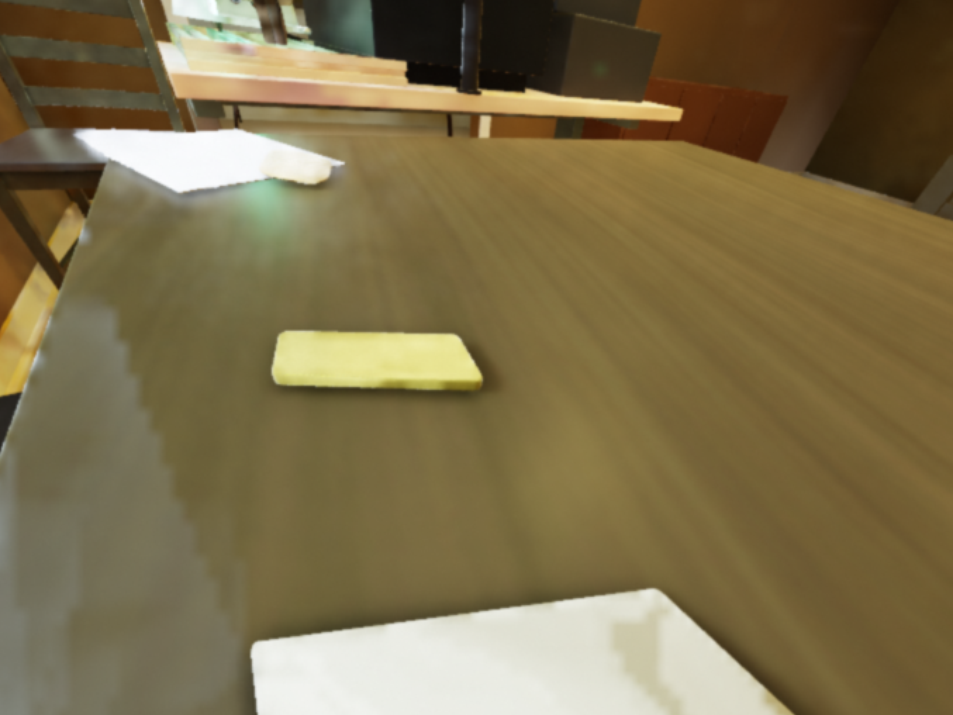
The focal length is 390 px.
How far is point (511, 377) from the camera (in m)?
0.189
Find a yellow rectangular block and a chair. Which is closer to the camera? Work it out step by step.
Yellow rectangular block: pixel (431, 361), depth ≈ 18.0 cm
Chair: pixel (42, 168), depth ≈ 106.4 cm
Comparison: 18.0 < 106.4
Closer: yellow rectangular block
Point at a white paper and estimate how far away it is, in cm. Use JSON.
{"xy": [161, 158], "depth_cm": 36.3}
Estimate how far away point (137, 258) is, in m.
0.232
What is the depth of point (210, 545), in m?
0.116
